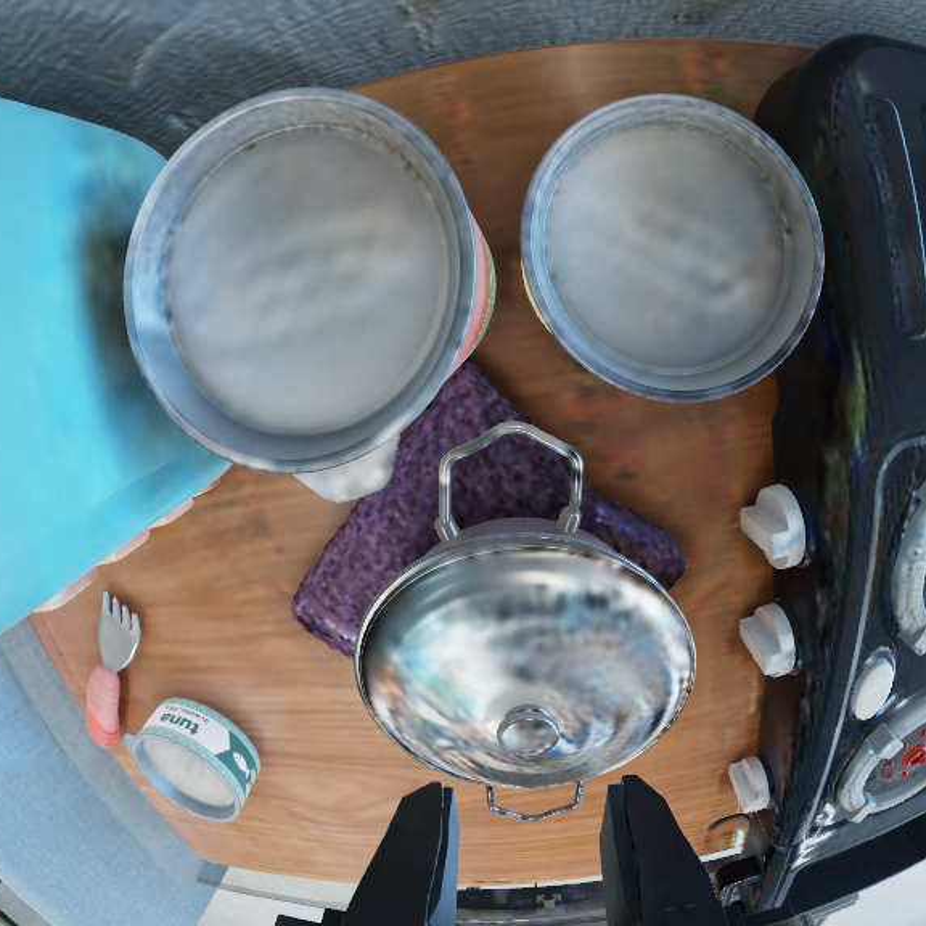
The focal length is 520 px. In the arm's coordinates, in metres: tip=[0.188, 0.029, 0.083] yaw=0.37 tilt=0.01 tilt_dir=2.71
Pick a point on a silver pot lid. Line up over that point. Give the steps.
Silver pot lid: at (528, 618)
Where the gripper would land: (528, 745)
Gap right in the picture ≈ -0.001 m
Gap up in the picture ≈ 0.036 m
Picture right, in the arm's axes = (cos(yaw), sin(yaw)) = (cos(0.37), sin(0.37)) = (0.932, 0.362)
Picture up, in the arm's axes = (-sin(yaw), cos(yaw)) = (-0.362, 0.932)
Move = gap right × picture right + gap up × picture up = -0.001 × (0.932, 0.362) + 0.036 × (-0.362, 0.932) = (-0.014, 0.033) m
New position = tip + move = (0.188, 0.029) + (-0.014, 0.033) = (0.174, 0.062) m
Distance to move = √((-0.014)² + 0.033²) = 0.036 m
Lined up already (within 0.02 m)? 0.036 ≥ 0.02, so no
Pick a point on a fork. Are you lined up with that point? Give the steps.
Fork: at (121, 634)
Where the gripper would land: (528, 745)
Gap right in the picture ≈ -0.197 m
Gap up in the picture ≈ -0.031 m, ignoring height (the point only appears above the landing spot because of the viewpoint)
Picture right, in the arm's axes = (cos(yaw), sin(yaw)) = (cos(0.37), sin(0.37)) = (0.932, 0.362)
Picture up, in the arm's axes = (-sin(yaw), cos(yaw)) = (-0.362, 0.932)
Move = gap right × picture right + gap up × picture up = -0.197 × (0.932, 0.362) + (-0.031) × (-0.362, 0.932) = (-0.172, -0.100) m
New position = tip + move = (0.188, 0.029) + (-0.172, -0.100) = (0.016, -0.071) m
Distance to move = √((-0.172)² + (-0.100)²) = 0.199 m
Lined up (within 0.02 m)? 0.199 ≥ 0.02, so no
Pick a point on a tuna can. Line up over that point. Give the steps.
Tuna can: at (193, 772)
Where the gripper would land: (528, 745)
Gap right in the picture ≈ -0.165 m
Gap up in the picture ≈ -0.100 m
Picture right, in the arm's axes = (cos(yaw), sin(yaw)) = (cos(0.37), sin(0.37)) = (0.932, 0.362)
Picture up, in the arm's axes = (-sin(yaw), cos(yaw)) = (-0.362, 0.932)
Move = gap right × picture right + gap up × picture up = -0.165 × (0.932, 0.362) + (-0.100) × (-0.362, 0.932) = (-0.118, -0.153) m
New position = tip + move = (0.188, 0.029) + (-0.118, -0.153) = (0.070, -0.124) m
Distance to move = √((-0.118)² + (-0.153)²) = 0.193 m
Lined up already (within 0.02 m)? 0.193 ≥ 0.02, so no
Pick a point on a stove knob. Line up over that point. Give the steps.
Stove knob: at (778, 505)
Where the gripper would land: (528, 745)
Gap right in the picture ≈ 0.079 m
Gap up in the picture ≈ 0.051 m
Picture right, in the arm's axes = (cos(yaw), sin(yaw)) = (cos(0.37), sin(0.37)) = (0.932, 0.362)
Picture up, in the arm's axes = (-sin(yaw), cos(yaw)) = (-0.362, 0.932)
Move = gap right × picture right + gap up × picture up = 0.079 × (0.932, 0.362) + 0.051 × (-0.362, 0.932) = (0.055, 0.076) m
New position = tip + move = (0.188, 0.029) + (0.055, 0.076) = (0.243, 0.105) m
Distance to move = √(0.055² + 0.076²) = 0.094 m
Lined up already (within 0.02 m)? 0.094 ≥ 0.02, so no
